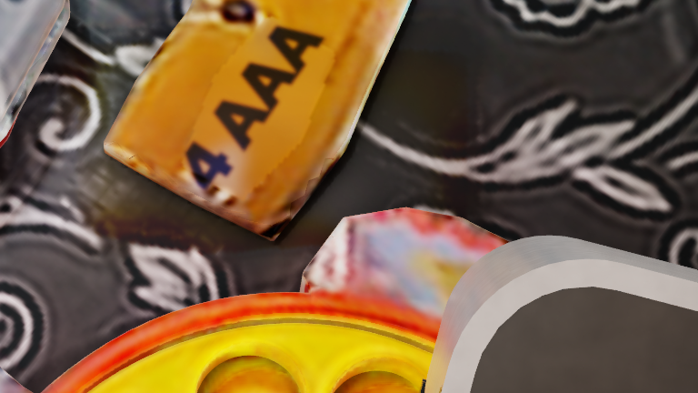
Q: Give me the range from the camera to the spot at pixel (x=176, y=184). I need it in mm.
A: 546mm
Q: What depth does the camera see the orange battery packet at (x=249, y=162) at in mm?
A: 546mm
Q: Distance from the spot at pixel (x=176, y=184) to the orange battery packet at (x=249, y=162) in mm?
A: 16mm
